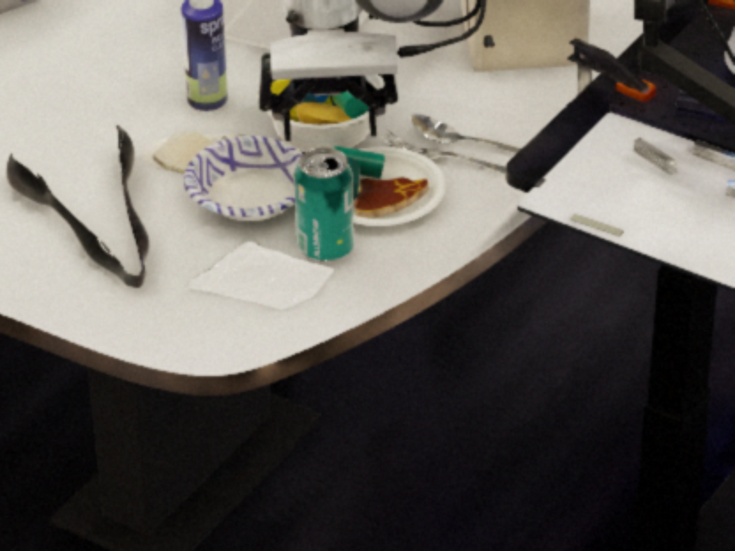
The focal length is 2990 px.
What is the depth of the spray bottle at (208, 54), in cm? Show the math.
True size ≈ 5.0 cm
Endpoints: (183, 56), (225, 54)
Size in the image = √((225 - 183)² + (56 - 54)²) = 42 px
Distance = focal length × true size / size in the image = 2990 × 5.0 / 42 = 356.0 cm
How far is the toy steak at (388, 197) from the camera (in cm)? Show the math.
True size ≈ 7.5 cm
Endpoints: (357, 199), (421, 196)
Size in the image = √((421 - 357)² + (199 - 196)²) = 64 px
Distance = focal length × true size / size in the image = 2990 × 7.5 / 64 = 350.4 cm
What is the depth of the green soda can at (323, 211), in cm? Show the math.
True size ≈ 13.1 cm
Endpoints: (322, 146), (325, 263)
Size in the image = √((325 - 322)² + (263 - 146)²) = 117 px
Distance = focal length × true size / size in the image = 2990 × 13.1 / 117 = 334.8 cm
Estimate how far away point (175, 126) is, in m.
3.581
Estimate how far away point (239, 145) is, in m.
3.489
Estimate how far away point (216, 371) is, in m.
3.224
